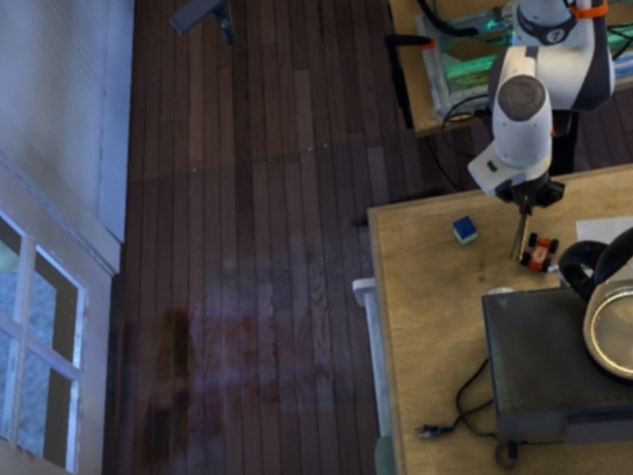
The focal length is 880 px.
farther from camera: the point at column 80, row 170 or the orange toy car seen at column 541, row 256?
the point at column 80, row 170

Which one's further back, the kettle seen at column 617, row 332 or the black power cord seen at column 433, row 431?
the black power cord

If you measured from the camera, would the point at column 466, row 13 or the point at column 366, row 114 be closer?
the point at column 466, row 13

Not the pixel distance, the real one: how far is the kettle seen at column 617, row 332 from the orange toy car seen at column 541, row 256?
0.4 m

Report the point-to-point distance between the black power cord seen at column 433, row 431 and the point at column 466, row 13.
1.0 m

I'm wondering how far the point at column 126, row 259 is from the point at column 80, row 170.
0.4 m

